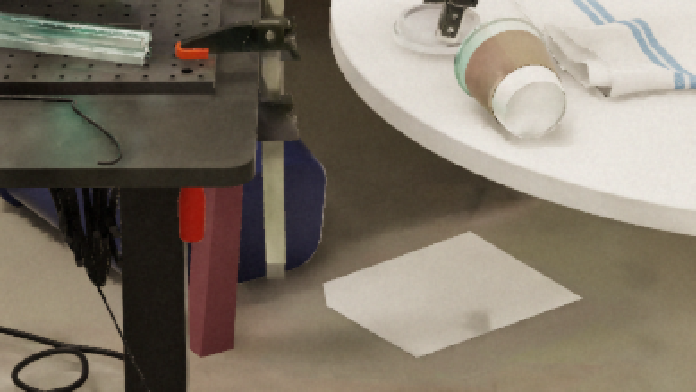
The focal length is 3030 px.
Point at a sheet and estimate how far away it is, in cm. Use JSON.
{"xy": [473, 285], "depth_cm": 405.2}
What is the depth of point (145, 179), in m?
2.62
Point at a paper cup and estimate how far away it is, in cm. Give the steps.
Position in the image: (532, 97)
Endpoints: (472, 30), (561, 119)
Size in pixels = sqrt((561 - 472)^2 + (119 - 30)^2) = 126 px
Real size: about 11.5 cm
Depth = focal length * real size / size in pixels = 3030 * 11.5 / 126 = 276.5 cm
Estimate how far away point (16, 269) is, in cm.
408.4
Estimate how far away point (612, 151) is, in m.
2.66
